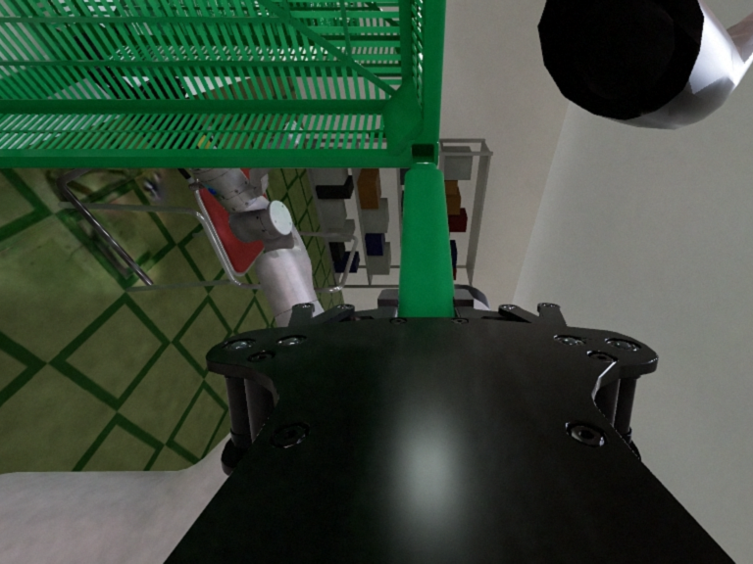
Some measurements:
Query: For the tool to point directly at the green plastic organizer at (34, 86), does it move up or down in the camera picture? Tell me briefly.
Result: Go up.
Query: Sideways, where's the green plastic organizer at (34, 86) compared to the fingertips? Tell me briefly.
Result: Estimate: 28.4 cm to the left.
Query: how far forward along the tool axis is the green plastic organizer at (34, 86) relative to the finger tips
Tell me briefly.
Result: 11.6 cm or so.
